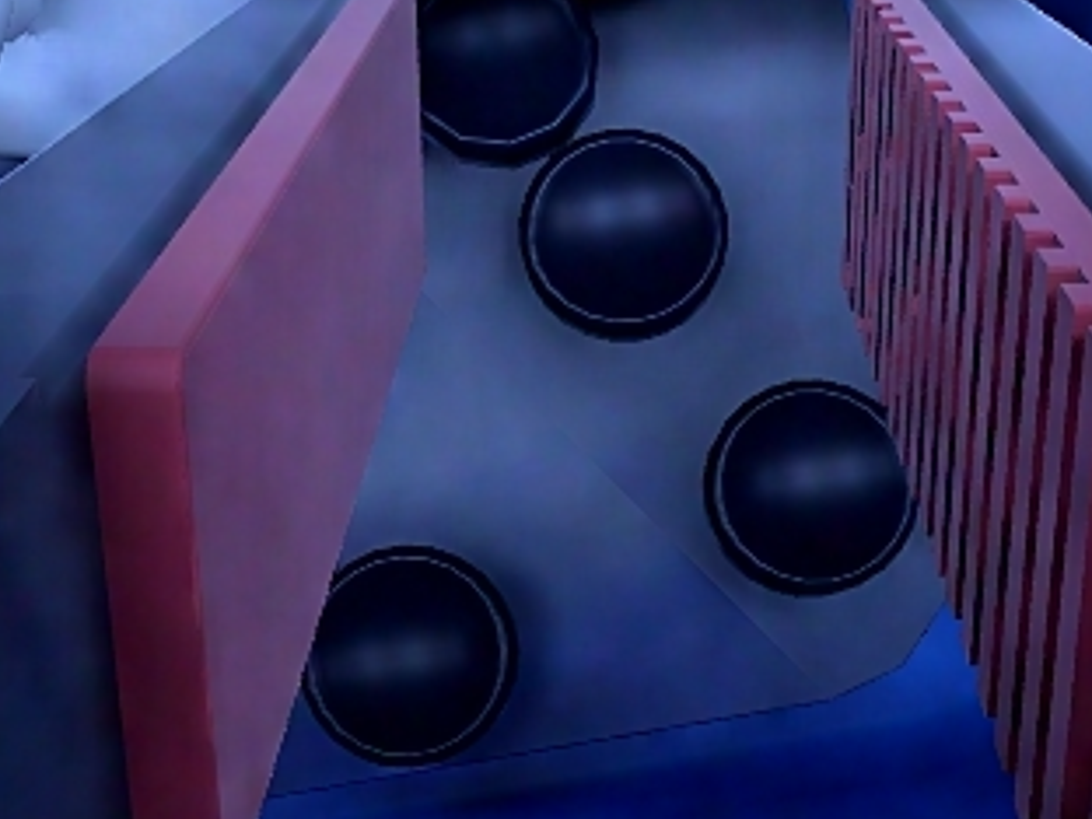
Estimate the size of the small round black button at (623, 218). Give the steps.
Real span ≈ 1.7 cm
Edge pixels: (623, 130), (623, 342)
Span in the image = 342 - 130 = 212 px
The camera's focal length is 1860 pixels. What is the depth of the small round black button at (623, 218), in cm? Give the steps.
Depth = focal length * real span / span in the image = 1860 * 1.7 / 212 = 14.9 cm
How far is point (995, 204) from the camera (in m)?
0.075
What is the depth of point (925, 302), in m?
0.093
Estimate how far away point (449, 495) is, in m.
0.146
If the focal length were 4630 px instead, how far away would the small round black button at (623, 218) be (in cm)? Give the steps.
Depth = focal length * real span / span in the image = 4630 * 1.7 / 212 = 37.1 cm
